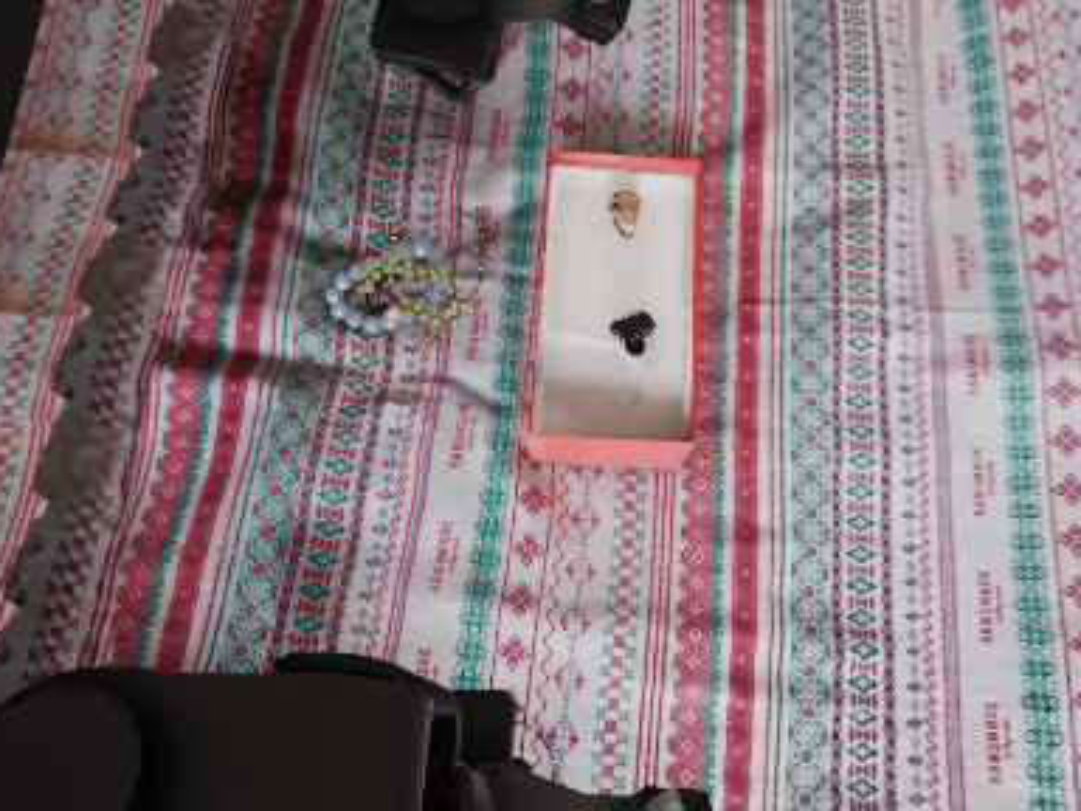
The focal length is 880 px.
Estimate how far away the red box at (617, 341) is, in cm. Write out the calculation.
True size ≈ 19.3 cm
Endpoints: (611, 463), (627, 155)
Size in pixels = √((627 - 611)² + (463 - 155)²) = 308 px
Distance from the camera = focal length × true size / size in pixels = 880 × 19.3 / 308 = 55.1 cm
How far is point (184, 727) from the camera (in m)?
0.230
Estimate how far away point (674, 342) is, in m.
0.532
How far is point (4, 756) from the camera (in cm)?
21.2
